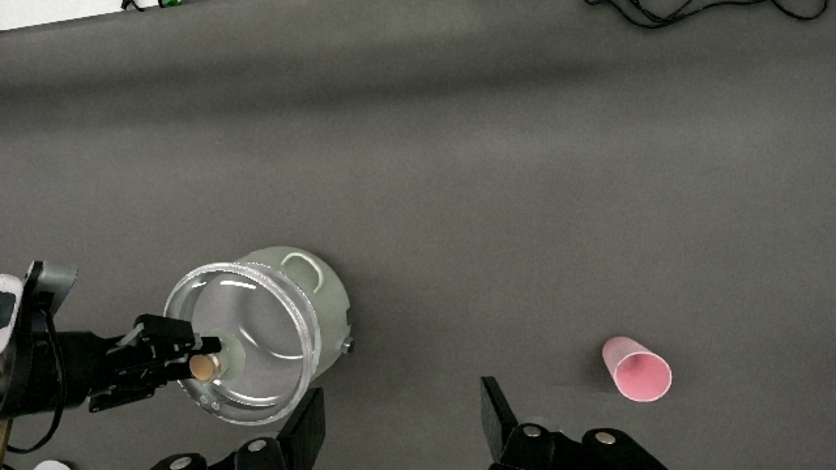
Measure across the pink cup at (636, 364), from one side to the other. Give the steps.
Physical size ≈ 7.7 cm
Edges: (620, 391), (647, 348)
Size in the image = √((647 - 620)² + (391 - 348)²) = 51 px
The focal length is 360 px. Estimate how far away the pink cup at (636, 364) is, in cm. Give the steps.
Distance = focal length × physical size / size in the image = 360 × 7.7 / 51 = 54.4 cm
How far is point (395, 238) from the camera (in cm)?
64.4
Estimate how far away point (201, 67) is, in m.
0.67
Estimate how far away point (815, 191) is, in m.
0.53
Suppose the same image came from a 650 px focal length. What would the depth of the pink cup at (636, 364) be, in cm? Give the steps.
Distance = focal length × physical size / size in the image = 650 × 7.7 / 51 = 98.1 cm
